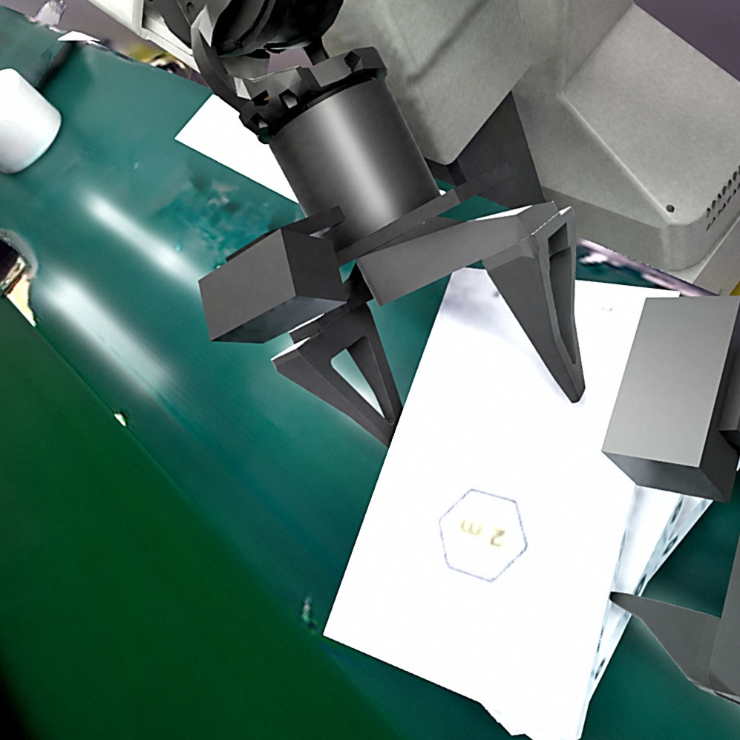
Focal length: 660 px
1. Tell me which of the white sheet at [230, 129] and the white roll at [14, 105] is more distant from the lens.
the white roll
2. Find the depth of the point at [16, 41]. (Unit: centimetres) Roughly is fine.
about 103 centimetres
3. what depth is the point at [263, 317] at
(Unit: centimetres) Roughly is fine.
about 21 centimetres
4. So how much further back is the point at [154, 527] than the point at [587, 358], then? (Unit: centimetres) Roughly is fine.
about 21 centimetres
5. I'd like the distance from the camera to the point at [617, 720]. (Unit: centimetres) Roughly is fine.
about 33 centimetres
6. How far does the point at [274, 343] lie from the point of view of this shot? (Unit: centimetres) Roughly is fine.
about 54 centimetres
